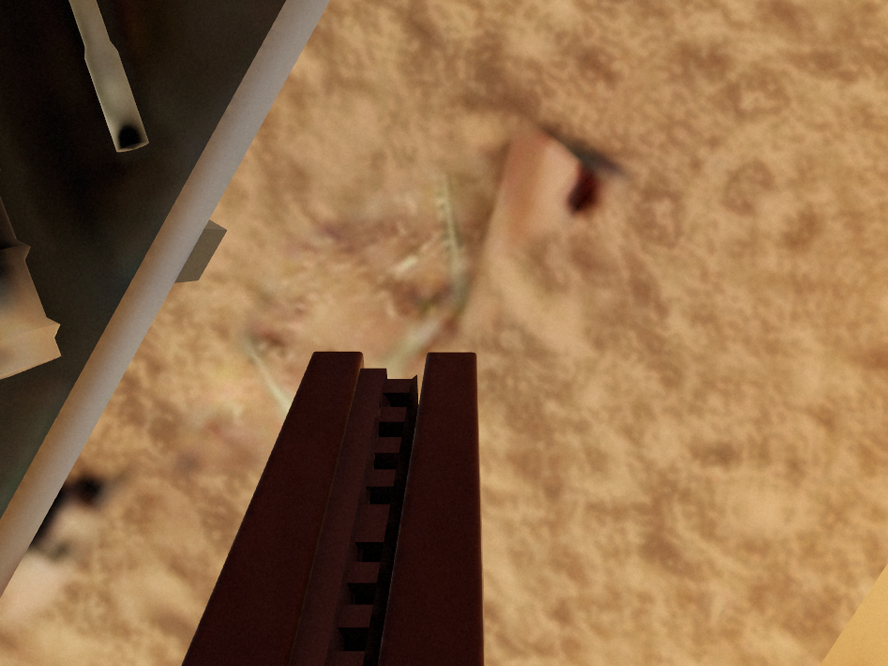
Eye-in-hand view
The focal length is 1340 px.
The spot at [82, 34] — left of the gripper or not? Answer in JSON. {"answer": true}
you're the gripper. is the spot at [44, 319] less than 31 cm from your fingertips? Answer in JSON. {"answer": true}
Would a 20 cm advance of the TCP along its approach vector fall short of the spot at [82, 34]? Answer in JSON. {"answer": false}
